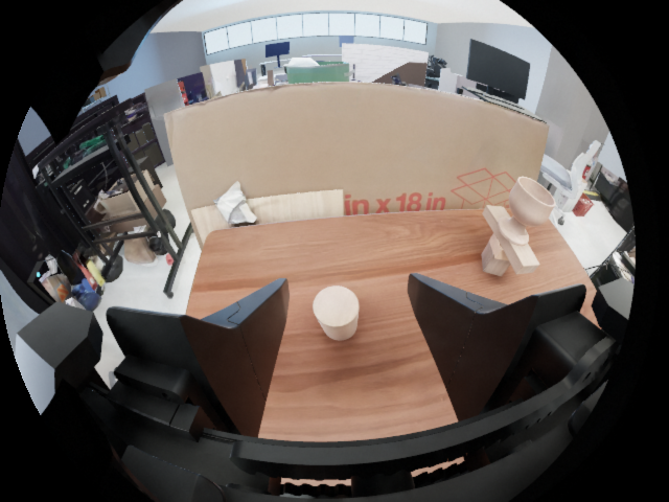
**Question:** If I'm looking through this camera, how far away is the wooden cube near (499, 269)?
**Answer:** Approximately 0.227 m.

**Question:** If I'm looking through this camera, how far away is pixel (436, 124)?
**Answer:** Approximately 0.254 m.

**Question:** If I'm looking through this camera, how far away is the cardboard backdrop near (443, 159)?
**Answer:** Approximately 0.284 m.

**Question:** If I'm looking through this camera, how far away is the wooden cylinder near (331, 304)?
**Answer:** Approximately 0.153 m.

**Question:** If I'm looking through this camera, how far away is the wooden rectangular block near (524, 254)?
**Answer:** Approximately 0.179 m.

